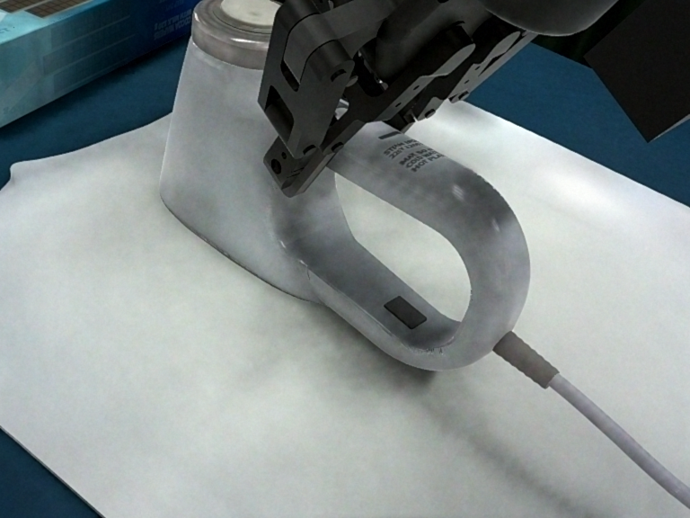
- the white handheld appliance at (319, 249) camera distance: 326 millimetres
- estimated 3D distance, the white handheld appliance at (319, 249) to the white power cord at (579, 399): 134 millimetres
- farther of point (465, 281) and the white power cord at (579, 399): Point (465, 281)
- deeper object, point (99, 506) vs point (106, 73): Point (106, 73)
